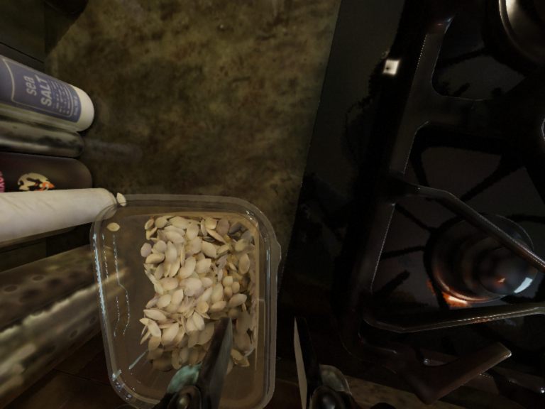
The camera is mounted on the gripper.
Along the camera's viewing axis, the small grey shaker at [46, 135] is 16.9 centimetres out.
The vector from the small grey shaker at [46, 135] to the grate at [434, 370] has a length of 39.9 centimetres.
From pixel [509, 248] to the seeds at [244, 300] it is 19.7 centimetres.
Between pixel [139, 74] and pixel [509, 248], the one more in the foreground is pixel [509, 248].
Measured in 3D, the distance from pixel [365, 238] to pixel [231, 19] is 23.7 centimetres.
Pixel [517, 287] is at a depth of 14.5 centimetres.
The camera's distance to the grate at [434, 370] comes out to 14.3 centimetres.
